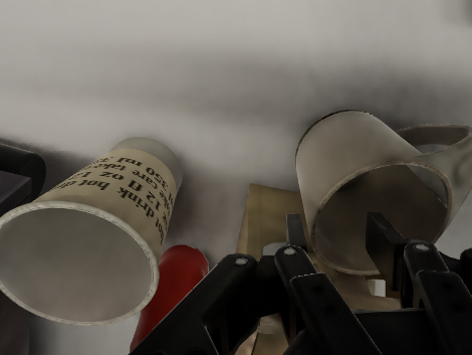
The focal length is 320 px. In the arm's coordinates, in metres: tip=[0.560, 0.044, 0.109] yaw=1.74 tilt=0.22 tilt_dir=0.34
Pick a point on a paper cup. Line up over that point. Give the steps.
Paper cup: pixel (83, 276)
Going straight down, the gripper lands at: (306, 155)
Error right in the image ≈ -0.158 m
Error up in the image ≈ -0.050 m
Image right, in the arm's axes = (cos(yaw), sin(yaw)) = (cos(1.74), sin(1.74)) = (-0.168, 0.986)
Image up, in the arm's axes = (-sin(yaw), cos(yaw)) = (-0.986, -0.168)
Move = error right × image right + error up × image up = -0.158 × (-0.168, 0.986) + (-0.050) × (-0.986, -0.168) = (0.076, -0.147) m
Target = tip + move = (0.560, 0.044) + (0.076, -0.147) = (0.636, -0.103) m
Distance to move = √(0.076² + (-0.147)²) = 0.165 m
Lined up before the move (within 0.02 m)? 0.165 ≥ 0.02, so no
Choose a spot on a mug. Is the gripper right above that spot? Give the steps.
Mug: pixel (399, 184)
Going straight down, the gripper lands at: (306, 155)
Error right in the image ≈ 0.069 m
Error up in the image ≈ -0.020 m
Image right, in the arm's axes = (cos(yaw), sin(yaw)) = (cos(1.74), sin(1.74)) = (-0.168, 0.986)
Image up, in the arm's axes = (-sin(yaw), cos(yaw)) = (-0.986, -0.168)
Move = error right × image right + error up × image up = 0.069 × (-0.168, 0.986) + (-0.020) × (-0.986, -0.168) = (0.008, 0.071) m
Target = tip + move = (0.560, 0.044) + (0.008, 0.071) = (0.568, 0.115) m
Distance to move = √(0.008² + 0.071²) = 0.071 m
Lined up (within 0.02 m)? 0.071 ≥ 0.02, so no
